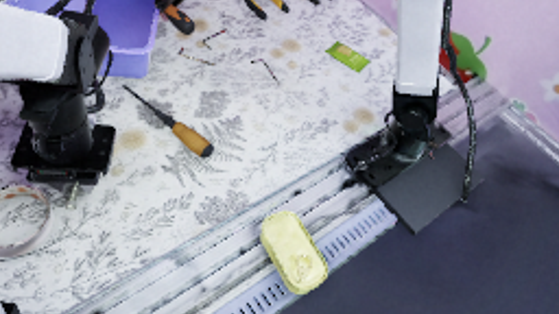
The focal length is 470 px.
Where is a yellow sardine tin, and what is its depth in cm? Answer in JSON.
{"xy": [291, 232], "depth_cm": 61.6}
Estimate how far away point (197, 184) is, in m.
0.663
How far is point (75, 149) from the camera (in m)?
0.516
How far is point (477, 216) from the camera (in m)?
0.724
